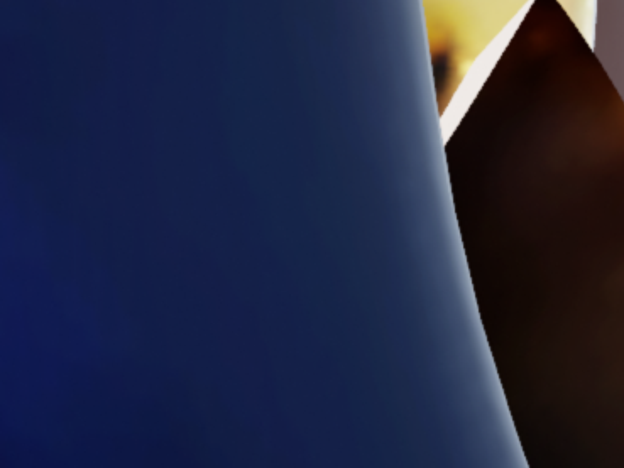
In this image, the depth of the surface at (x=171, y=460) is roughly 0.591 m.
Relative to the camera, the surface at (x=175, y=117) sits at a depth of 0.626 m.
From where the picture was taken, the surface at (x=235, y=369) is about 0.604 m away.
The surface at (x=129, y=200) sits 0.614 m from the camera.
The z-distance from the camera to the surface at (x=389, y=406) is 0.618 m.
Measured point to point, the surface at (x=235, y=369) and the surface at (x=171, y=460) are 0.021 m apart.
